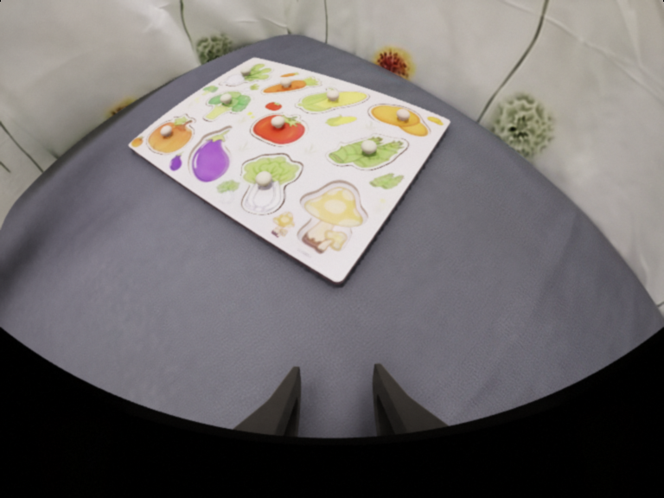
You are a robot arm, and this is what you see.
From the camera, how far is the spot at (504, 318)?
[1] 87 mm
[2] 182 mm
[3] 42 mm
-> [2]
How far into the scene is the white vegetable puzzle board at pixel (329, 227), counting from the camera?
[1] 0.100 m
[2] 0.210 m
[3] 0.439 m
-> [2]
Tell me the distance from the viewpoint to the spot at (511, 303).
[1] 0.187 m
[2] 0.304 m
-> [1]
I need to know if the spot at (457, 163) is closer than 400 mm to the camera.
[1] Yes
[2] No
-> [1]
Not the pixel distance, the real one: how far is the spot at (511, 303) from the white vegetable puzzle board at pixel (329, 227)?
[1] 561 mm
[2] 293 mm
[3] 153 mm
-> [3]
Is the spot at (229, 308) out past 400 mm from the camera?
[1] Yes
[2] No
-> [2]
